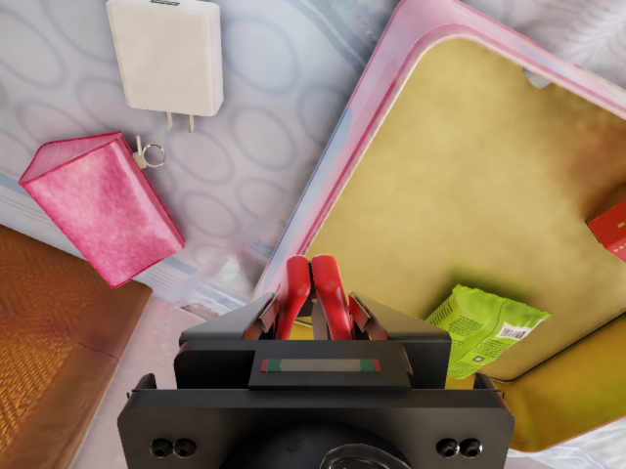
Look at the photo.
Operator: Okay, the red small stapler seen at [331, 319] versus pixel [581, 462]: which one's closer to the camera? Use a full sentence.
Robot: Weighing the red small stapler seen at [331, 319] against pixel [581, 462] for camera distance, the nearer is the red small stapler seen at [331, 319].
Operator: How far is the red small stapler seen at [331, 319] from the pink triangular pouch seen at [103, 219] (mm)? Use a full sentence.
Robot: Going straight from the red small stapler seen at [331, 319] to the pink triangular pouch seen at [103, 219] covers 164 mm.
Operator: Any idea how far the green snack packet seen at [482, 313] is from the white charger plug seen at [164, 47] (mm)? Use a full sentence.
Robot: The distance from the green snack packet seen at [482, 313] to the white charger plug seen at [164, 47] is 274 mm.
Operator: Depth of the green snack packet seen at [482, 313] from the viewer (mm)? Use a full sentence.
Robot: Seen from the camera, the green snack packet seen at [482, 313] lies at a depth of 299 mm.
